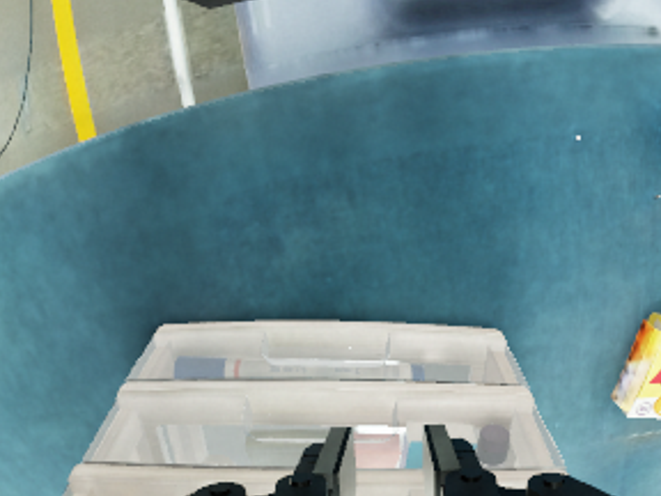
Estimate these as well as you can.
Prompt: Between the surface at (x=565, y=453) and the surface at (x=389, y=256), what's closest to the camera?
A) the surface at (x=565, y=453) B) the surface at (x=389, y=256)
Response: B) the surface at (x=389, y=256)

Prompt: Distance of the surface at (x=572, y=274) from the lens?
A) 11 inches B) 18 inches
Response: A) 11 inches

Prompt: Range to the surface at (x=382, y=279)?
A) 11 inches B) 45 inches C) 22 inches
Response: A) 11 inches

